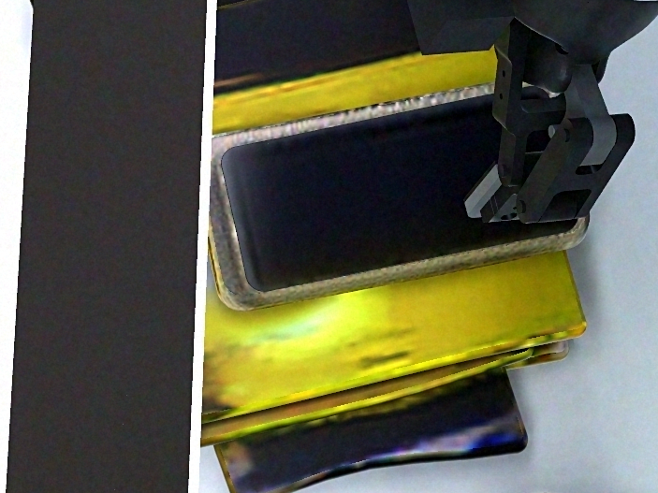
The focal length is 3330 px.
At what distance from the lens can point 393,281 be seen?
4.455ft

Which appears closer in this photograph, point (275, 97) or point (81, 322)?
point (81, 322)

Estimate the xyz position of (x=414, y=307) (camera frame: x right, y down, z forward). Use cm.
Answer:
(3.5, 2.5, 136.0)

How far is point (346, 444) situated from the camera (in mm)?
1355

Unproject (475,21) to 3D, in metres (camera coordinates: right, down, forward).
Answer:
(0.049, -0.075, 1.107)

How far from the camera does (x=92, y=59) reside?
0.763m

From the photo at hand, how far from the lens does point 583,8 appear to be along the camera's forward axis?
45.10 inches

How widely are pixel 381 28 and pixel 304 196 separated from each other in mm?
88

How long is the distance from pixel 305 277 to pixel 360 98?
88 millimetres

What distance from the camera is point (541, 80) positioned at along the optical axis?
3.910 feet

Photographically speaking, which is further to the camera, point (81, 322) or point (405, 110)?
point (405, 110)

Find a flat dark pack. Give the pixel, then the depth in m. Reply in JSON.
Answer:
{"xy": [315, 449], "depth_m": 1.353}

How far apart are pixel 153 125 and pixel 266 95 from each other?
62.8 centimetres

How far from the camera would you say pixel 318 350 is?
4.432ft

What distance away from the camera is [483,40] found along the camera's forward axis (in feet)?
3.685

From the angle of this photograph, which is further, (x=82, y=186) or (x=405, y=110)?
(x=405, y=110)

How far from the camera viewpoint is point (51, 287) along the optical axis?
0.744m

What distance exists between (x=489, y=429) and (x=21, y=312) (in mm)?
637
